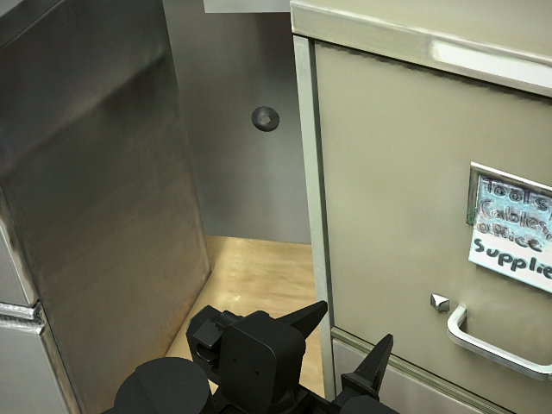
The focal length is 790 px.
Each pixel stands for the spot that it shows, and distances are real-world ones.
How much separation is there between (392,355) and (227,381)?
23.9cm

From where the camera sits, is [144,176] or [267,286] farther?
[267,286]

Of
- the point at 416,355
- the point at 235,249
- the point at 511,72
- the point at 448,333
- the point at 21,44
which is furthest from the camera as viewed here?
the point at 235,249

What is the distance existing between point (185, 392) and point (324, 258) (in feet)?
0.898

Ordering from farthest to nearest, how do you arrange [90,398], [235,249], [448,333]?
[235,249] > [90,398] > [448,333]

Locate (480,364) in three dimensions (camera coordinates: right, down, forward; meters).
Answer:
(0.170, 0.131, 0.659)

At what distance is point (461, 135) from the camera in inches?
21.46

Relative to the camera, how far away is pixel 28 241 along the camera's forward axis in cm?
93.8

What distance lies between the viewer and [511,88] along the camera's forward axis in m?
0.495

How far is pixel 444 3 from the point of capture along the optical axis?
1.786 ft

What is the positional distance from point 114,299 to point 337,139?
2.072 feet

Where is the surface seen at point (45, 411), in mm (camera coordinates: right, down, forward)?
(-318, 282, 1093)

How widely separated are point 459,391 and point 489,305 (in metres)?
0.113

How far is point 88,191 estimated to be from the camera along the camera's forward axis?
1.052 metres

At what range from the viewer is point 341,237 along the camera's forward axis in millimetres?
685

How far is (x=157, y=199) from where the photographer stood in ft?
4.106

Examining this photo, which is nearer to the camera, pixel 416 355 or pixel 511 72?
pixel 511 72

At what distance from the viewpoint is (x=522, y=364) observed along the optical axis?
0.583m

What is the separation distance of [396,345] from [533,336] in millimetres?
146

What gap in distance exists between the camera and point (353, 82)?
0.581 meters

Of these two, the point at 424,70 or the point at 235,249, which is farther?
the point at 235,249

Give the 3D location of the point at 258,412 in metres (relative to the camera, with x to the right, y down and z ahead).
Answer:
(-0.012, 0.136, 0.525)

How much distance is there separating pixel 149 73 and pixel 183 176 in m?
0.217
